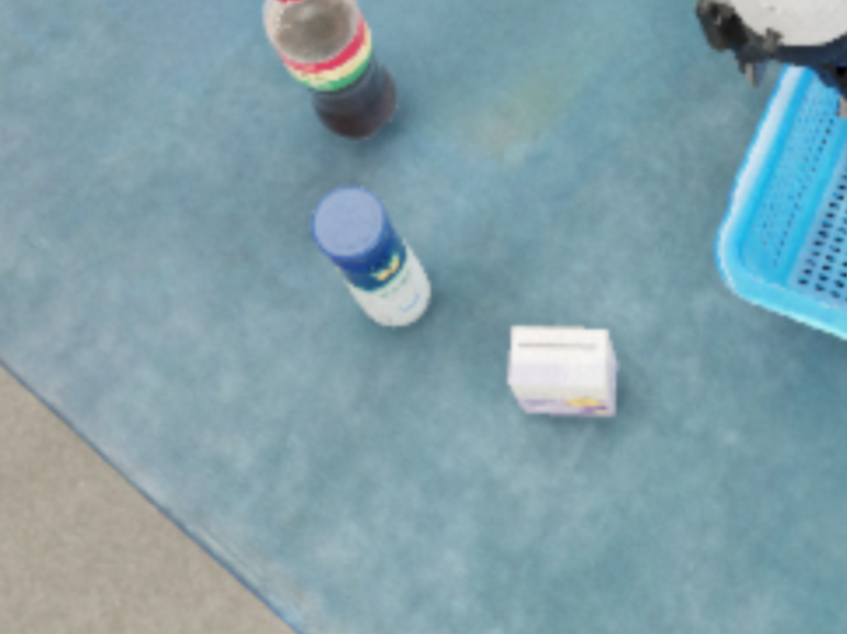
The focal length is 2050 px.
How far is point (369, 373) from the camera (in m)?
1.47
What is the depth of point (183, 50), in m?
1.55
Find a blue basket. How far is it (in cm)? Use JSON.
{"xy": [785, 120], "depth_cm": 137.4}
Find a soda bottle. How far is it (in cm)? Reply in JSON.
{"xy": [323, 43], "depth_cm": 134.4}
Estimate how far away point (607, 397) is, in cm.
138.9
